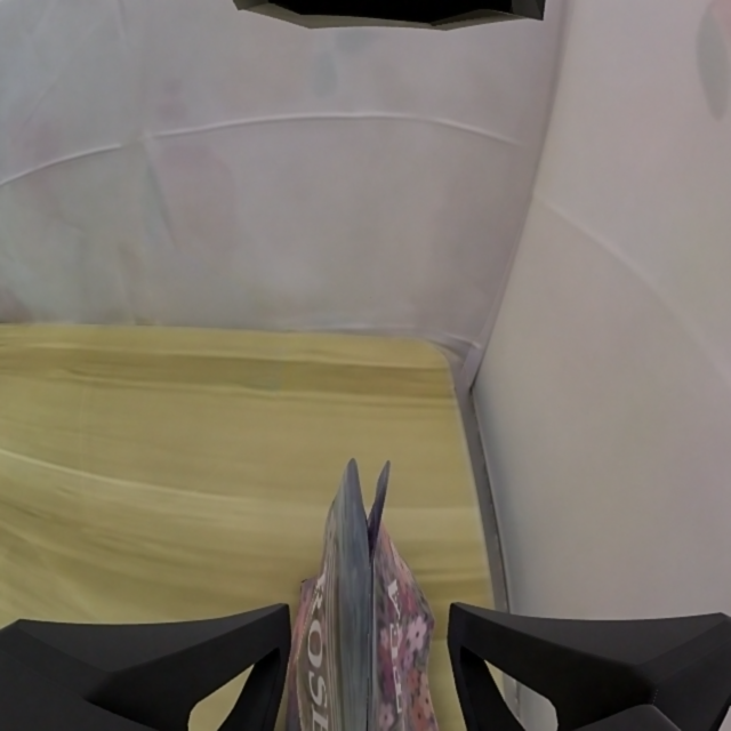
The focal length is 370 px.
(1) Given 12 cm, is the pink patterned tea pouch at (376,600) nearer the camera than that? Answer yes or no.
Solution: yes
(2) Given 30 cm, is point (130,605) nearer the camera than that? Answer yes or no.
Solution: yes
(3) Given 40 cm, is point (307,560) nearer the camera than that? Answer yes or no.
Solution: yes
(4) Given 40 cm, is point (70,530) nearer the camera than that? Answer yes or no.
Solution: yes
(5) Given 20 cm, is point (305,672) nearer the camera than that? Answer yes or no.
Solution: yes
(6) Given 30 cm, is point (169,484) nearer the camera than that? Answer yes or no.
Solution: yes
